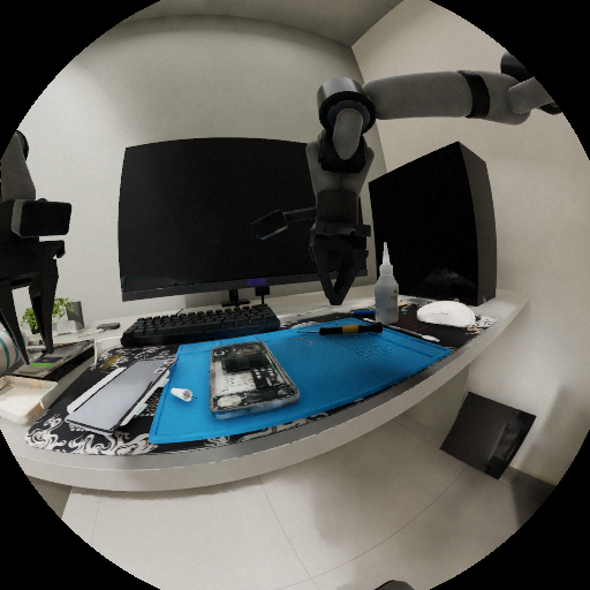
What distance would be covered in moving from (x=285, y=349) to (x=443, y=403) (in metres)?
1.046

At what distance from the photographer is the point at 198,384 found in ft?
0.682

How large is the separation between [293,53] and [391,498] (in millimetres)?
2266

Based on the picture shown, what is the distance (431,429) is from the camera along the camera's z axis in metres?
0.901

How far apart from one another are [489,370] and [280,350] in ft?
3.117

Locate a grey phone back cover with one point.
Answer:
[92,410]

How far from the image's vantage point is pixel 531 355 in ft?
1.555

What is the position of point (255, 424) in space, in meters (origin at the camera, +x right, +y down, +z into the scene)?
(-0.029, 0.095, 0.143)

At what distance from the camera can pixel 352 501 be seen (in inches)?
23.13

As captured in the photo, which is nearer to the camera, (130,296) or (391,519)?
(130,296)

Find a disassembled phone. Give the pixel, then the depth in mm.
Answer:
(259,385), 190 mm

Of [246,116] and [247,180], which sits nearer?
[247,180]

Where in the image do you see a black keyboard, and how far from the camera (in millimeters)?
(168, 326), 344 millimeters

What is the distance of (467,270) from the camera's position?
43.3 cm

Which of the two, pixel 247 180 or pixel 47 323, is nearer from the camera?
pixel 47 323

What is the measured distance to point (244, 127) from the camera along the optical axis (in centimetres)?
74.2

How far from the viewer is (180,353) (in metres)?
0.292

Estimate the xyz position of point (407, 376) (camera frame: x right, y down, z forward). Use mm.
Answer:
(112, 81, 193)

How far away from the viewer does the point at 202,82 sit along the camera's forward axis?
0.623m

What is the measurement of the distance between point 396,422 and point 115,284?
1.501 metres
